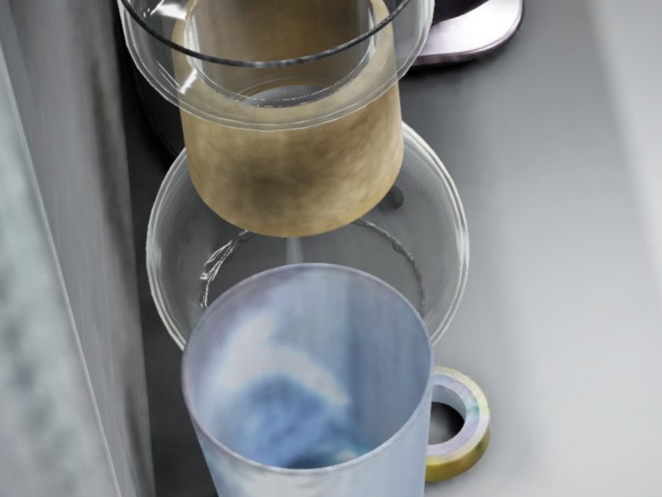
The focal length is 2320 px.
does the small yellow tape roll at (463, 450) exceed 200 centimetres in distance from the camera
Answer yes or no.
no
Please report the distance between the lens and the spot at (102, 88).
93.6 centimetres
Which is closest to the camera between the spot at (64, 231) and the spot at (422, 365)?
the spot at (64, 231)
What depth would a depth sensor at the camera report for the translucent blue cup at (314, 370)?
88.6 centimetres
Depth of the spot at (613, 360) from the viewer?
95.2 centimetres
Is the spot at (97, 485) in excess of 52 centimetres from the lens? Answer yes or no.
yes
